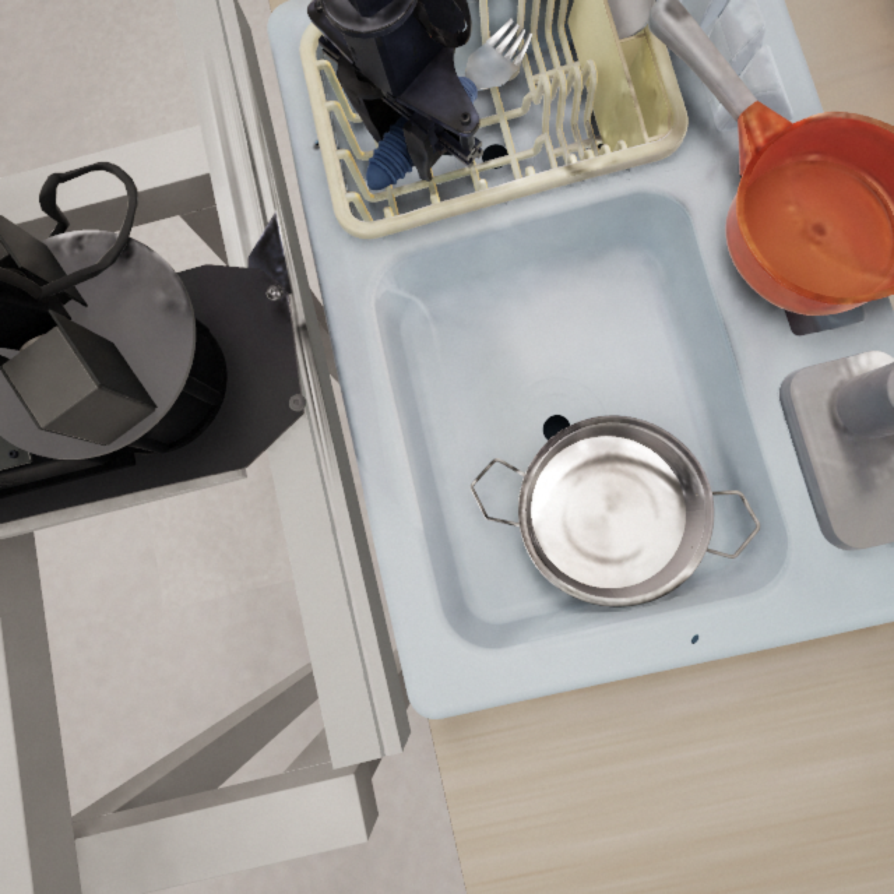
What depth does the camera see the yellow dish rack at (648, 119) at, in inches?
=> 13.6
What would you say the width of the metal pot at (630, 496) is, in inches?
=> 3.8
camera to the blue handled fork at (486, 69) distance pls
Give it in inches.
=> 14.5
